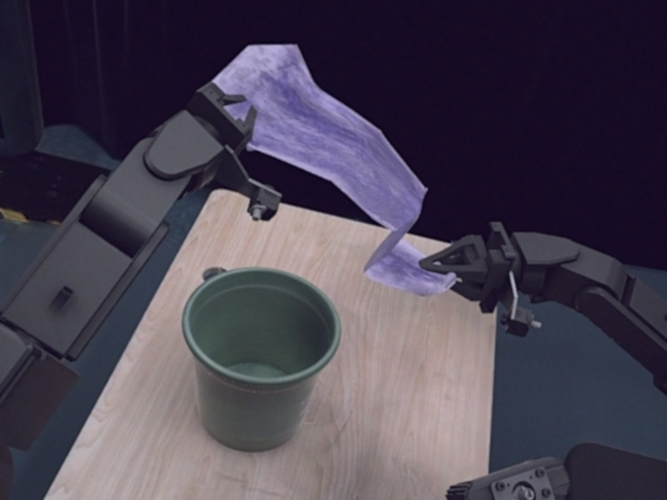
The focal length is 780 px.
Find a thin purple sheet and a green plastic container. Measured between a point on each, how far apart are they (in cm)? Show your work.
Thin purple sheet: at (314, 143), depth ≈ 84.7 cm
Green plastic container: at (238, 337), depth ≈ 122.8 cm
Difference in the image plane ≈ 28.3 cm
Depth difference = 122.8 - 84.7 = 38.1 cm
Total distance = √(difference in the image plane² + depth difference²) = √(28.3² + 38.1²) = 47.5 cm
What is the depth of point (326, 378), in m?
1.280
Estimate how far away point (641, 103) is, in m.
2.207
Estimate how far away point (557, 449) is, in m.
2.028
